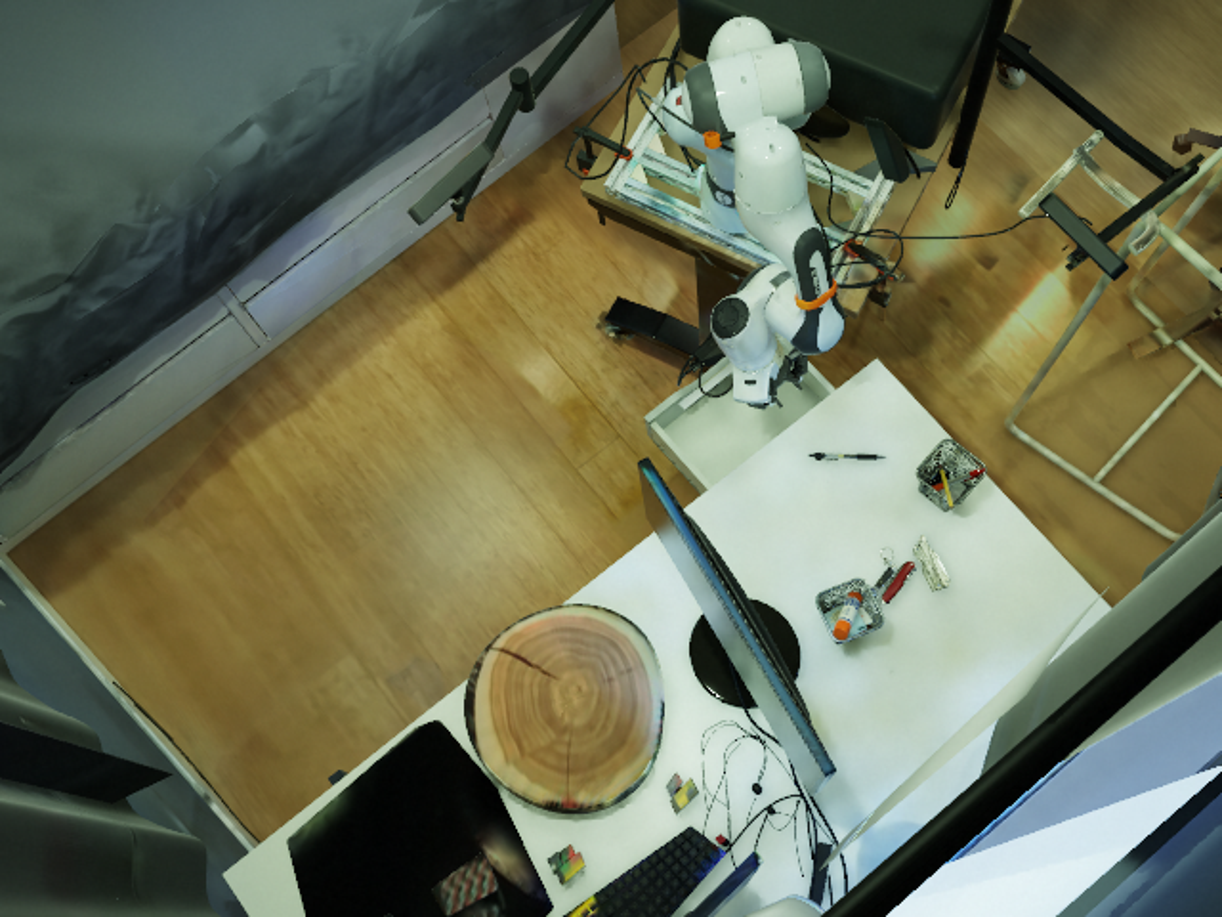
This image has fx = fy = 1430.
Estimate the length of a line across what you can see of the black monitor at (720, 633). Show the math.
True span: about 16.6 cm
Edge pixels: (690, 660), (759, 601)
Apparent span = sqrt((759 - 690)^2 + (660 - 601)^2) = 91 px
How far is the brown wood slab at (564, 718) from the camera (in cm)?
248.7
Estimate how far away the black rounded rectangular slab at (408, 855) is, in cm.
246.9
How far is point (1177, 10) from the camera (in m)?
3.750
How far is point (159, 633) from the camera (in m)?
3.438
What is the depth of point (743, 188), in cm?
212.7
